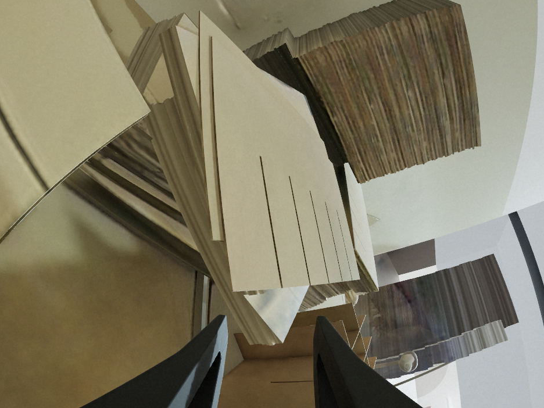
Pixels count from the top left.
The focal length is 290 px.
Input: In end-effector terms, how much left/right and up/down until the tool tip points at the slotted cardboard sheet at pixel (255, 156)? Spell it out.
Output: Left two centimetres, up four centimetres.
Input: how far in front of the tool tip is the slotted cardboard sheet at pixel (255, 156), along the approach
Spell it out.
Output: Thirteen centimetres.
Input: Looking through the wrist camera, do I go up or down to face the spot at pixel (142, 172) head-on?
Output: Up.
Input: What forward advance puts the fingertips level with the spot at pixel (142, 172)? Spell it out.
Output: Thirteen centimetres.
